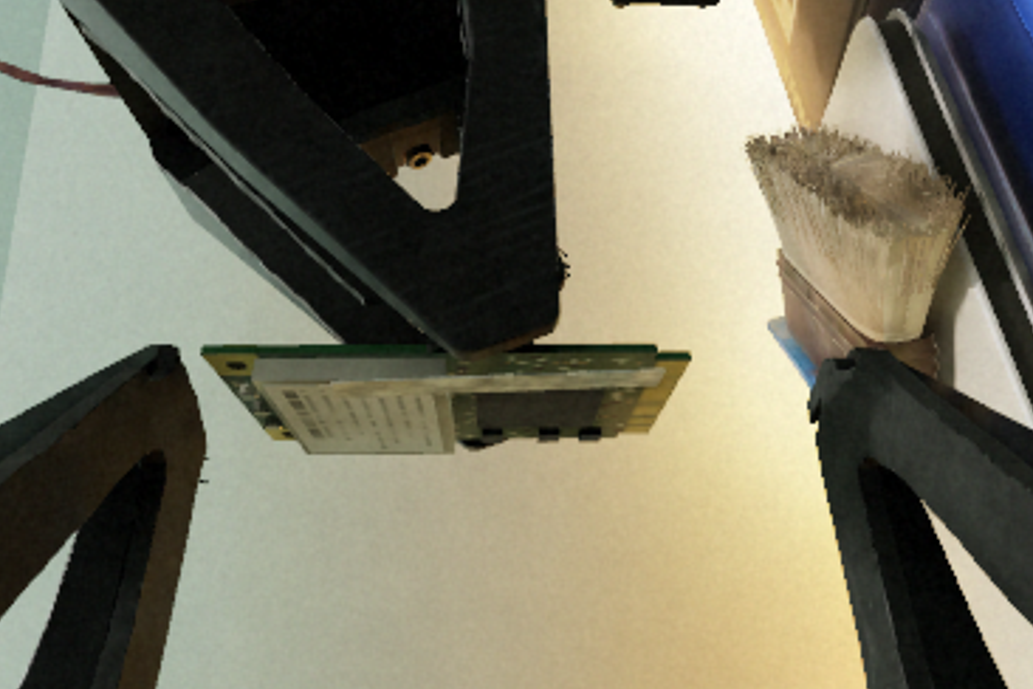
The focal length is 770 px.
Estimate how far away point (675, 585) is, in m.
0.36
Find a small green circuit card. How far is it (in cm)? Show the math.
Pixel: (427, 408)
Opposite edges: (239, 399), (668, 399)
Apparent span = 668 − 239 = 429 px
True span ≈ 5.0 cm
Distance from the camera = focal length × true span ÷ apparent span = 770 × 5.0 ÷ 429 = 9.0 cm
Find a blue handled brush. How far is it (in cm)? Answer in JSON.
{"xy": [865, 275], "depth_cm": 18.8}
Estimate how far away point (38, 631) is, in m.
0.41
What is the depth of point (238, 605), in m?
0.39
